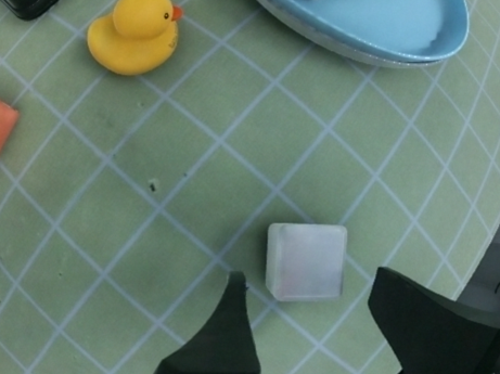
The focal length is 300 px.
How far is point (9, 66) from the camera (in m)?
0.152
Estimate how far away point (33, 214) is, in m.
0.153
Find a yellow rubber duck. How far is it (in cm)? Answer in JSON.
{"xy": [146, 31], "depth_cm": 12.1}
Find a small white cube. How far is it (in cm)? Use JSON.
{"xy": [311, 249], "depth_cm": 12.3}
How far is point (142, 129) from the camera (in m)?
0.152
